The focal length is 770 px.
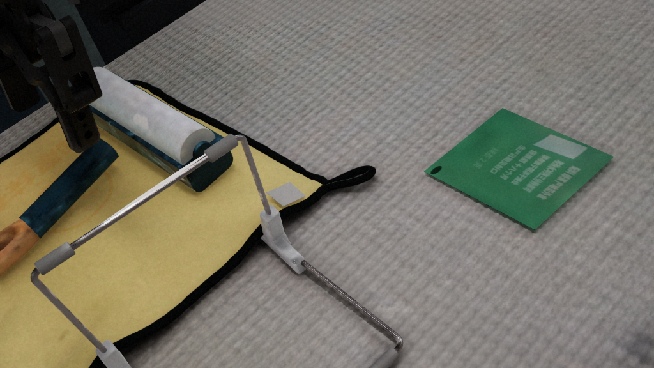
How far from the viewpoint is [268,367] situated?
49.9 centimetres

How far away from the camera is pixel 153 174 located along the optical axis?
64.4 centimetres

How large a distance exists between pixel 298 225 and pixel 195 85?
8.62 inches

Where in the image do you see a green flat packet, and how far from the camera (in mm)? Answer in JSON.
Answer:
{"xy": [516, 178], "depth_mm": 558}

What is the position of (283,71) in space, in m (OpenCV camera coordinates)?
(-0.041, -0.105, 0.713)

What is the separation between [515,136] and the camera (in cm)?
58.8

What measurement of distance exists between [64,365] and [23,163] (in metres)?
0.242

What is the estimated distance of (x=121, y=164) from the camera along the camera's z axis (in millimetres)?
658

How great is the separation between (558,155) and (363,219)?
0.495 feet

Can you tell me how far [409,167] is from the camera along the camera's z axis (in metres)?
0.595

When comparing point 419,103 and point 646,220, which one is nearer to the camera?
point 646,220

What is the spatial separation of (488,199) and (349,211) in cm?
10.3

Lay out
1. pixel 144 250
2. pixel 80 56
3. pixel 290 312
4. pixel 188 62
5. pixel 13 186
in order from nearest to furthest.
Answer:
pixel 80 56
pixel 290 312
pixel 144 250
pixel 13 186
pixel 188 62

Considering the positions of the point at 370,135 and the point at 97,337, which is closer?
the point at 97,337

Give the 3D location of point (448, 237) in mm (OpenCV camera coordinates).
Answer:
(85, 38, 541)

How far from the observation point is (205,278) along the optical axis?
55.3cm

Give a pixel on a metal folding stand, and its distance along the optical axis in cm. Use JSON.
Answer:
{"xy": [116, 360], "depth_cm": 48.8}

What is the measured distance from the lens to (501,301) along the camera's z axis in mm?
496

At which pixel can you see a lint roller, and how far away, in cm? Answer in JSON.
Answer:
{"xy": [176, 137], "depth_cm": 59.3}

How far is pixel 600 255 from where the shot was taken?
50.5cm
